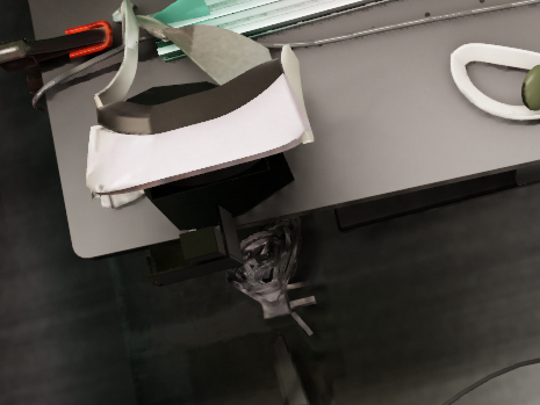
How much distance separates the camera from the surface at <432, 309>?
205 cm
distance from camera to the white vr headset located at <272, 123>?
107 cm
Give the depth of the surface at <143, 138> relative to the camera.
110 cm
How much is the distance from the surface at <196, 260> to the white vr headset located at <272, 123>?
17 cm
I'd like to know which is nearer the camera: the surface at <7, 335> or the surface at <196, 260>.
the surface at <196, 260>
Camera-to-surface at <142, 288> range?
213 cm
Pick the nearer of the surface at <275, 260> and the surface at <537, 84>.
the surface at <537, 84>
